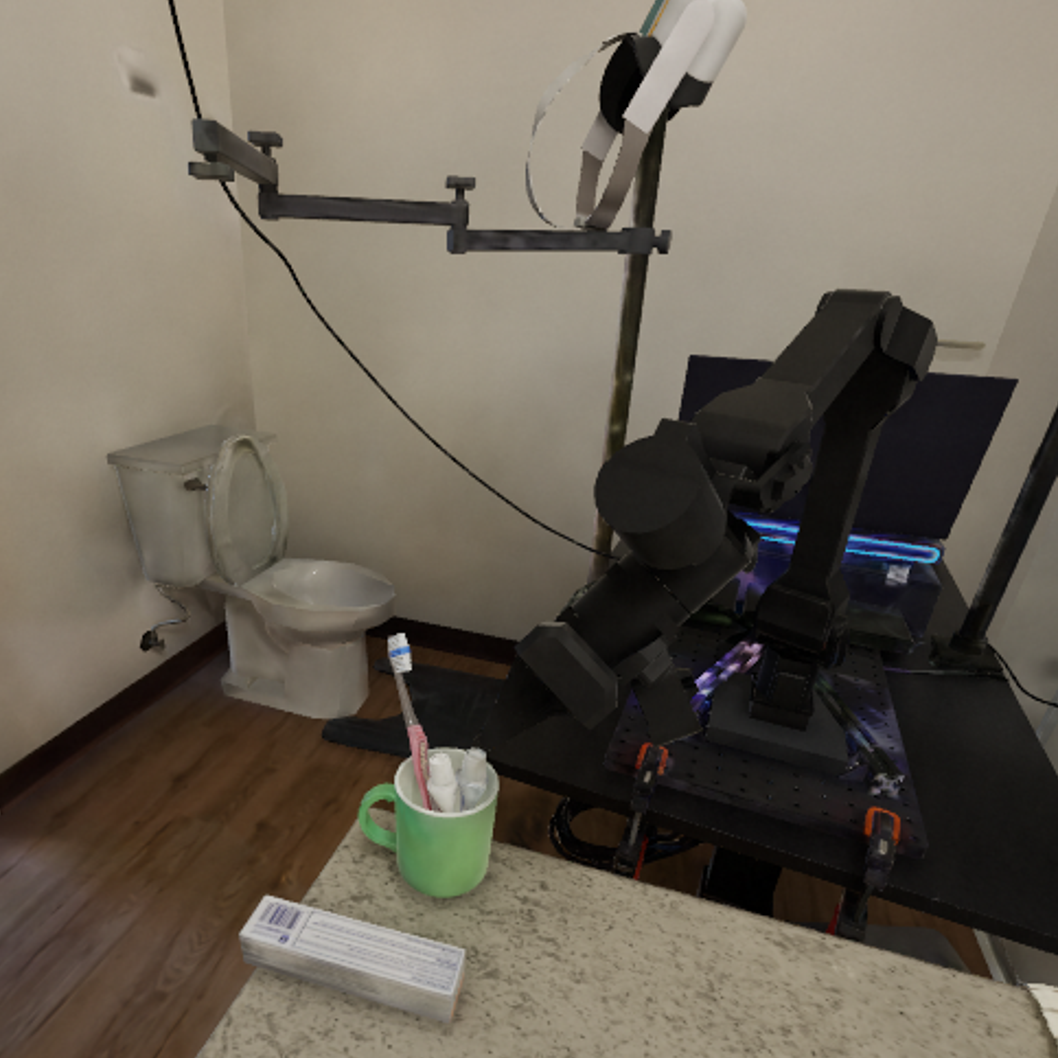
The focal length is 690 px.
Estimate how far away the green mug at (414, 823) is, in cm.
52.3
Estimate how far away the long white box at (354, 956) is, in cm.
44.8
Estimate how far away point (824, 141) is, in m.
1.654
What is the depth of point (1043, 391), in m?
1.443
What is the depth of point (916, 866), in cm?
63.4
